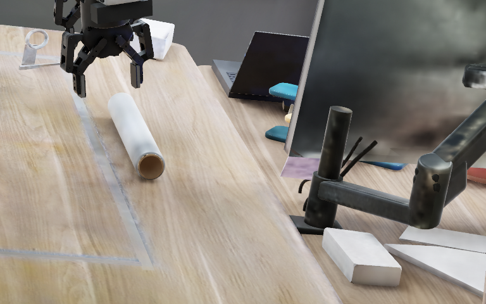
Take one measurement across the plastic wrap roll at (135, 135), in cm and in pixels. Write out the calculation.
Real size ~ 4.6 cm
Opposite edges: (123, 142), (148, 129)
Size in pixels = sqrt((148 - 123)**2 + (142 - 129)**2) = 28 px
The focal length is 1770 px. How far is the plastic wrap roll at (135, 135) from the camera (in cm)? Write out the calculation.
Depth = focal length * real size / size in pixels = 1770 * 4.6 / 28 = 290.8 cm
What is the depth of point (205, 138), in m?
3.007
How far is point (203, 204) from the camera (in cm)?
267.2
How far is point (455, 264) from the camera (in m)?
2.676
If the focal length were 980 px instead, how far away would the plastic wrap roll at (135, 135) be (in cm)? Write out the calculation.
Depth = focal length * real size / size in pixels = 980 * 4.6 / 28 = 161.0 cm
